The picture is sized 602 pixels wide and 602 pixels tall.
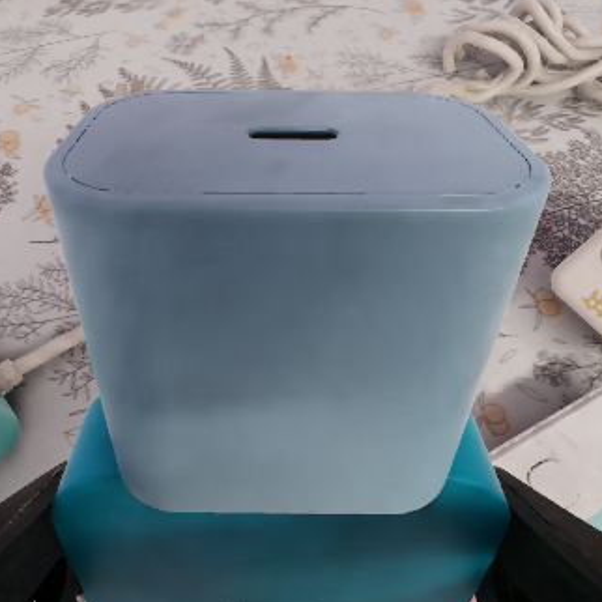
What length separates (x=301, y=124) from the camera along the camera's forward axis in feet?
0.16

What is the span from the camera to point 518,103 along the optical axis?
1.092 ft

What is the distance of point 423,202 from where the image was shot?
38 millimetres

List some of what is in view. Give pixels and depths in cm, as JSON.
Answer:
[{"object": "light blue block", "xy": [186, 230], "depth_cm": 3.7}]

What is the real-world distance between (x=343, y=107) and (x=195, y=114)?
0.01 meters

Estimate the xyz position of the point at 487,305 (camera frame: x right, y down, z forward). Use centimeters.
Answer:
(1.5, 0.0, 4.5)

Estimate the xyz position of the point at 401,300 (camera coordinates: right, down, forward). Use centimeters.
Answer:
(0.8, 0.0, 4.3)

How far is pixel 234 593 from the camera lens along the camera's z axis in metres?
0.09

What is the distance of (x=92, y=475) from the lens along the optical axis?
0.07 meters

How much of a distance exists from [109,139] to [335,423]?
0.113ft

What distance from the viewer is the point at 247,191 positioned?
38 mm

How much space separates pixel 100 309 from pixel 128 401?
0.44 inches

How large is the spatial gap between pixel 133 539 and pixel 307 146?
6.3 cm

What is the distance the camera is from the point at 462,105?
2.15 inches

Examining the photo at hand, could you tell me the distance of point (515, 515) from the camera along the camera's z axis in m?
0.08
